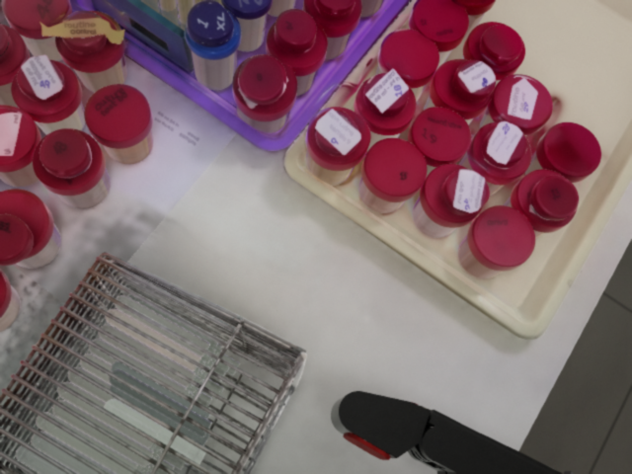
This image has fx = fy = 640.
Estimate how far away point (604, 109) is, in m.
0.656
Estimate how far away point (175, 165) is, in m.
0.588
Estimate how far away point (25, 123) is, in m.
0.524
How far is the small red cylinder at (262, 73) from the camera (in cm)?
56.2
